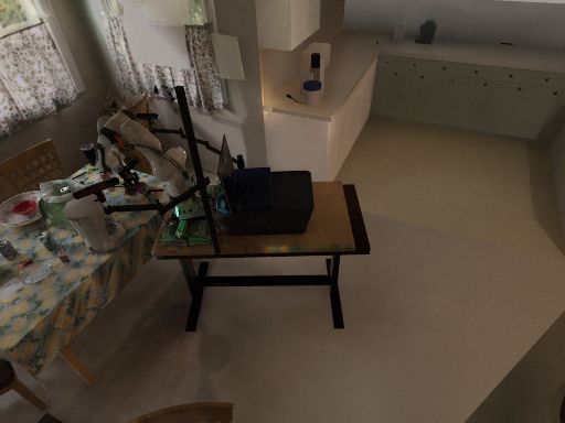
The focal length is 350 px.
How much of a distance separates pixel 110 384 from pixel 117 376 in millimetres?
60

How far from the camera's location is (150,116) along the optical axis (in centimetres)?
243.3

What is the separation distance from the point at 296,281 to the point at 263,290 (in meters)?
0.325

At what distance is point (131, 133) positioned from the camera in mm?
1807

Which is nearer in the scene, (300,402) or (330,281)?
(300,402)

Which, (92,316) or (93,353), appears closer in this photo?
(92,316)

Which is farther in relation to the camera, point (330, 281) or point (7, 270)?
point (330, 281)

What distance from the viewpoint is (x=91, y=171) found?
106.49 inches

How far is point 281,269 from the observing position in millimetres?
2897

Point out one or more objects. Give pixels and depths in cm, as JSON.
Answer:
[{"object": "black storage tub", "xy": [287, 183], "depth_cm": 208.4}, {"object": "drink can", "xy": [50, 243], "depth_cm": 205.8}, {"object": "clear plastic dish", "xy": [40, 267], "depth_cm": 200.5}, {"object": "dark blue box", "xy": [256, 196], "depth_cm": 193.2}, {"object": "chair", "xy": [30, 156], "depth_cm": 262.3}, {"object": "red bowl", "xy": [22, 207], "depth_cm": 236.1}]

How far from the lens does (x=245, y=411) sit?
83.06 inches

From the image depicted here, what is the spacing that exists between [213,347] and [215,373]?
18.4 centimetres

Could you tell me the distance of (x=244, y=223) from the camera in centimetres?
197.2

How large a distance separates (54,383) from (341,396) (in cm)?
182.3

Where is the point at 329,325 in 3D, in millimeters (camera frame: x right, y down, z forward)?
(332, 809, 2508)

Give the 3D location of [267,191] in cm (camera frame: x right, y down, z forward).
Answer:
(-8.3, -11.3, 196.5)

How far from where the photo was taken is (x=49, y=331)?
1809 millimetres

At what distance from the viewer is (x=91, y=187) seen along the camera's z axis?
1.356 meters
